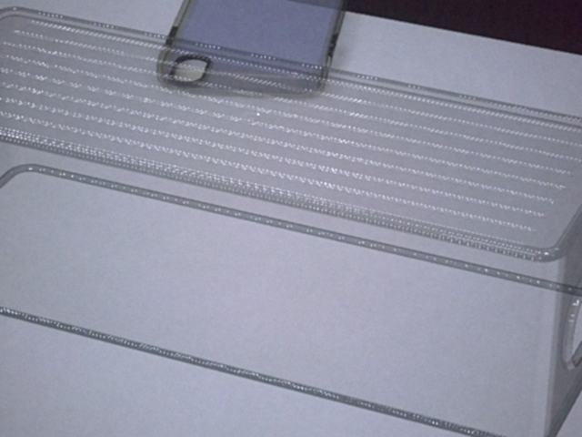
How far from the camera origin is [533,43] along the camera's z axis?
209.7 centimetres

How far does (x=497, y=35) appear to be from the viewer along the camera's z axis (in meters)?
2.115

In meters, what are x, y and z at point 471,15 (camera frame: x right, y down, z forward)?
(0.187, -0.210, 2.118)

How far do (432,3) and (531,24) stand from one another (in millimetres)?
108

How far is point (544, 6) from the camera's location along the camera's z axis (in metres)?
2.072

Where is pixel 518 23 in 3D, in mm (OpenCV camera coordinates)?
(233, -199, 2096)

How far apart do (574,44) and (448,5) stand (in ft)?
0.455

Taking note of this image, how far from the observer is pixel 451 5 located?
2.120 metres

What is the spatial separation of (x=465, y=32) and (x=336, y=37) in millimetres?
1219

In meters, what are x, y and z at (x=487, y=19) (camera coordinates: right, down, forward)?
(0.203, -0.205, 2.112)

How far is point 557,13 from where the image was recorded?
206.8 cm

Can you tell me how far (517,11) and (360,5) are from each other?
173 mm

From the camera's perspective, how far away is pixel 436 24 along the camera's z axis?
84.07 inches

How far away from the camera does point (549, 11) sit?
81.53 inches

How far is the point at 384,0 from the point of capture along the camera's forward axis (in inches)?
84.44

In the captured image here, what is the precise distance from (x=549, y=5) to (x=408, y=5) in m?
0.154

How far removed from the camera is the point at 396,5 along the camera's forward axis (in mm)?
2142

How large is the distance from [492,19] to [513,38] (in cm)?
2.9
